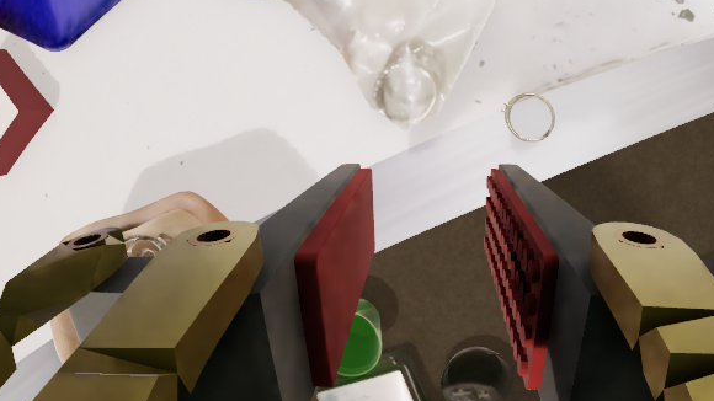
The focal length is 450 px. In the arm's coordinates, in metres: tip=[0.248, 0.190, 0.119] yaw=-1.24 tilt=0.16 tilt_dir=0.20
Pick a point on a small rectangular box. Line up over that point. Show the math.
Small rectangular box: at (4, 129)
Going straight down, the gripper lands at: (426, 190)
Offset right in the picture ≈ -0.187 m
Offset up in the picture ≈ 0.042 m
Picture right, in the arm's axes = (cos(yaw), sin(yaw)) = (cos(-1.24), sin(-1.24)) = (0.325, -0.946)
Picture up, in the arm's axes = (-sin(yaw), cos(yaw)) = (0.946, 0.325)
Move = offset right × picture right + offset up × picture up = -0.187 × (0.325, -0.946) + 0.042 × (0.946, 0.325) = (-0.021, 0.191) m
Target = tip + move = (0.248, 0.190) + (-0.021, 0.191) = (0.227, 0.381) m
Distance to move = √((-0.021)² + 0.191²) = 0.192 m
Lined up before moving (within 0.02 m)? 0.192 ≥ 0.02, so no
